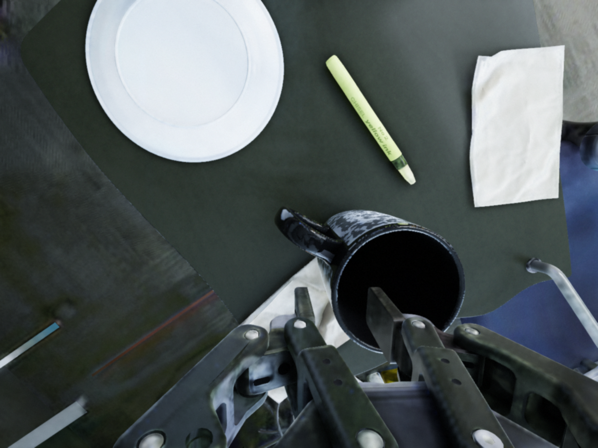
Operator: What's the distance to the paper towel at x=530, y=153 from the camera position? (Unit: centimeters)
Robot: 34.0 cm
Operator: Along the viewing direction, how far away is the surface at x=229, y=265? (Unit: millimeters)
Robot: 341 mm
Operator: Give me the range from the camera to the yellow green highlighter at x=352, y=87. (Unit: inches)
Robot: 11.9 in
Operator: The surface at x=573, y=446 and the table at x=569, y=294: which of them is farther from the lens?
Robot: the table at x=569, y=294
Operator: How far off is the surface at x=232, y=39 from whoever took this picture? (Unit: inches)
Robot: 11.4 in
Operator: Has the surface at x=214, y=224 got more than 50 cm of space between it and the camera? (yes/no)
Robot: no
